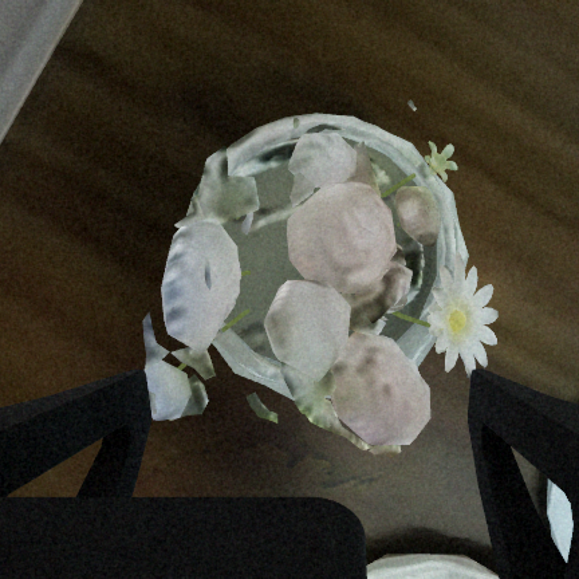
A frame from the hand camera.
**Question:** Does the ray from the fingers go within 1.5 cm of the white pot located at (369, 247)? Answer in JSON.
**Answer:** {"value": false}

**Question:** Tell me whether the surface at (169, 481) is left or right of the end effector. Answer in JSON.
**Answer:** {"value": "left"}

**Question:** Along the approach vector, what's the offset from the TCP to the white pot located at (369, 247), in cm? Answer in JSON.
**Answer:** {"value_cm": 4.1}

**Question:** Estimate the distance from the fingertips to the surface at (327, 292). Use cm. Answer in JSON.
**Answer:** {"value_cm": 3.3}

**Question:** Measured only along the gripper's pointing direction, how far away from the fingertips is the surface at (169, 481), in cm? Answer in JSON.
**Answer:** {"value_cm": 10.7}

